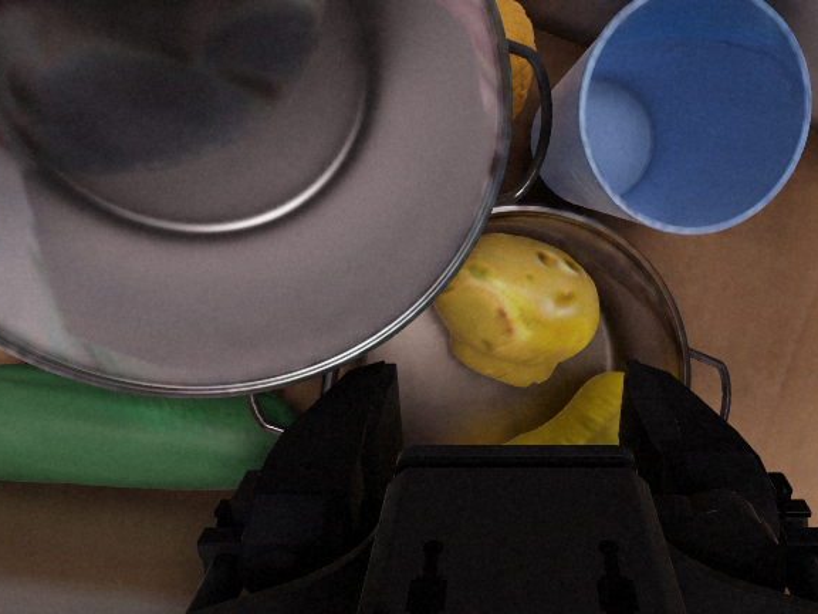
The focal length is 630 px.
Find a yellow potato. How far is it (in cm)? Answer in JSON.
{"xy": [499, 334], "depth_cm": 15.4}
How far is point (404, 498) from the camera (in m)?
0.063
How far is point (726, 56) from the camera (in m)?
0.138
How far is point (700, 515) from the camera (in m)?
0.084
